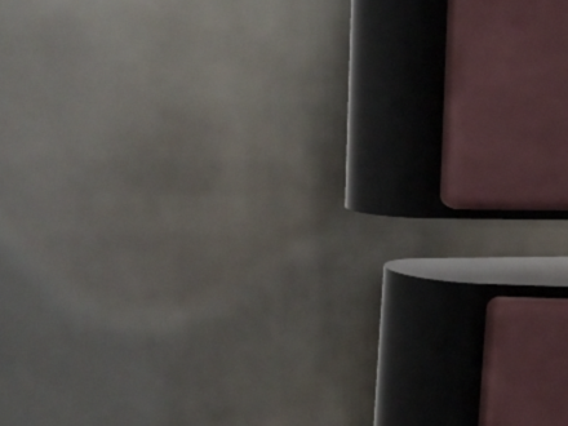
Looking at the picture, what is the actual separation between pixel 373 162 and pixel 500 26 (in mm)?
17

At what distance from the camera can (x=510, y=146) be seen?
0.337 feet

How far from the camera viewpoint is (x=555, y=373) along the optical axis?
10.0 cm

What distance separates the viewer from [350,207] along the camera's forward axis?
11.0 cm

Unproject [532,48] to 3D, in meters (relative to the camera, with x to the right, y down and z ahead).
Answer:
(0.023, -0.015, 0.102)

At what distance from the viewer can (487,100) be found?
0.334 ft

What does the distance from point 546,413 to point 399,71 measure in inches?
1.34

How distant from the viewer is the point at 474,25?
101 millimetres

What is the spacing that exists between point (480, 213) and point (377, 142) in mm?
12

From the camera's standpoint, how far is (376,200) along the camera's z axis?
0.106 m

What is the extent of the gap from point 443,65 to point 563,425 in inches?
1.36

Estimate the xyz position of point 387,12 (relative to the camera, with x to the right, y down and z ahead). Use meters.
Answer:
(0.010, -0.019, 0.104)

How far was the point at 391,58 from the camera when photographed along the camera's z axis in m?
0.104

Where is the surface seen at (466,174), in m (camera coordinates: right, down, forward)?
(0.017, -0.004, 0.103)

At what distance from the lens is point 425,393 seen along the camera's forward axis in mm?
102

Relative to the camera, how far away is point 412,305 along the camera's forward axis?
4.04 inches
